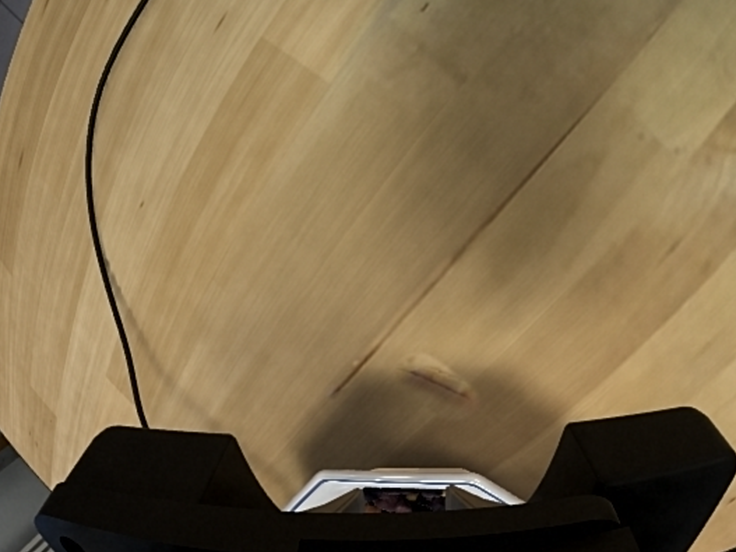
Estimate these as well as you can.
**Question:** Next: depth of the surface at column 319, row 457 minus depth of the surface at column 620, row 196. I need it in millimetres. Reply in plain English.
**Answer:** From the viewpoint, the surface at column 319, row 457 is farther than the surface at column 620, row 196 by approximately 87 millimeters.

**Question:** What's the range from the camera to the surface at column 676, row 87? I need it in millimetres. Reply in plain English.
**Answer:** From where the picture was taken, the surface at column 676, row 87 is about 139 millimeters away.

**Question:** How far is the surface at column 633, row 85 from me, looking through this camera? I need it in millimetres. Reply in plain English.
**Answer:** The camera sees the surface at column 633, row 85 at a depth of 145 millimeters.

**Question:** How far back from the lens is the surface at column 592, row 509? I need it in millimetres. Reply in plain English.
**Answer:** The estimated depth of the surface at column 592, row 509 from the camera is 32 millimeters.

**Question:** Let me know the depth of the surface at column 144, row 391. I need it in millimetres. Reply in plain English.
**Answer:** From the look of it, the surface at column 144, row 391 is 279 millimeters from the camera.

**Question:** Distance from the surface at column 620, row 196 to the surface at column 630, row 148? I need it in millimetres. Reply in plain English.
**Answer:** In the real scene, the surface at column 630, row 148 and the surface at column 620, row 196 are separated by 20 millimeters, point to point.

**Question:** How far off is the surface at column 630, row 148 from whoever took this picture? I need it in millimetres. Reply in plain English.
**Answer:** From the look of it, the surface at column 630, row 148 is 153 millimeters from the camera.

